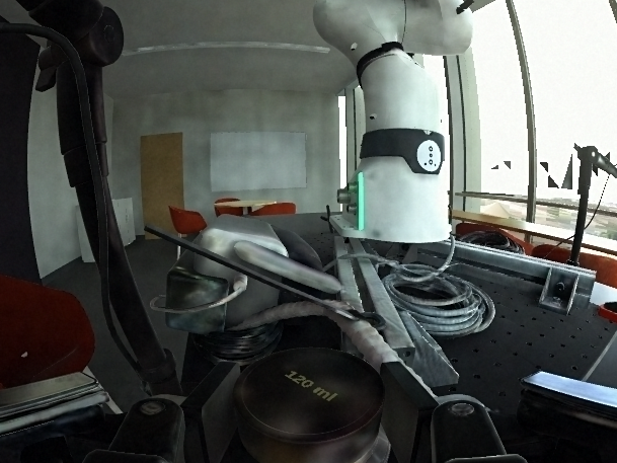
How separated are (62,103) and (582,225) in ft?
2.162

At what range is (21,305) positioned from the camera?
2.497ft

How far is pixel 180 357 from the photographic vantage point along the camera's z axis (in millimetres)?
1522

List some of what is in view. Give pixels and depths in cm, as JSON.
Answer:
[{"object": "grey cable coil", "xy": [455, 328], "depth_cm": 20.0}]

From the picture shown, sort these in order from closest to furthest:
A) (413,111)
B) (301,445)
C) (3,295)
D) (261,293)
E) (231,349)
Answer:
1. (301,445)
2. (231,349)
3. (261,293)
4. (413,111)
5. (3,295)

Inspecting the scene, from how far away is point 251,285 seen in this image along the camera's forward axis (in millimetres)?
236

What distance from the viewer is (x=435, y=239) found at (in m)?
0.334

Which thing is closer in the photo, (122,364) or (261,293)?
(261,293)

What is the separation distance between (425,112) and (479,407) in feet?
1.146

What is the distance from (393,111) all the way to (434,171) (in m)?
0.090

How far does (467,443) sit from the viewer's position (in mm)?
32

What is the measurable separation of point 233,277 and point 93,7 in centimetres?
21.3

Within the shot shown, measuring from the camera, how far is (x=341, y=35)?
32.9 cm

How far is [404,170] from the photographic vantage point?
0.330 meters

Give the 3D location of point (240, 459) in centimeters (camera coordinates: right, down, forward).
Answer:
(-2.2, 7.2, 6.8)

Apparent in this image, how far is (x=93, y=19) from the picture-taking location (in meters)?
0.078

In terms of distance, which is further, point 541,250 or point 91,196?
point 541,250

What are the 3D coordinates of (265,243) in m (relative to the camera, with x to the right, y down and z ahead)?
(-0.036, 0.010, 0.240)
